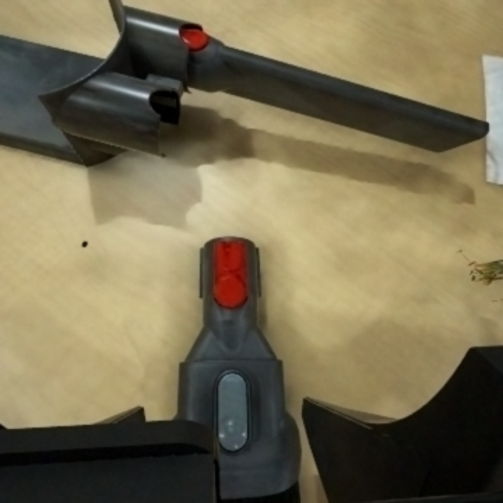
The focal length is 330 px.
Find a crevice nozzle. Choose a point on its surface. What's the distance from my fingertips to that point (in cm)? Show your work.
Where the fingertips would meet: pixel (224, 409), depth: about 15.2 cm
Crevice nozzle: pixel (439, 133), depth: about 23.3 cm
Ahead = object depth - fingertip depth = 23.3 - 15.2 = 8.1 cm
Right of the fingertips: about 14.8 cm
Down from the fingertips: about -15.7 cm
Total distance = sqrt(ahead^2 + right^2 + down^2) = sqrt(8.1^2 + 14.8^2 + (-15.7)^2) = 23.0 cm
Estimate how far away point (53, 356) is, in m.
0.208
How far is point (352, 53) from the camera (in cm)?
30.8
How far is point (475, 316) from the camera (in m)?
0.230
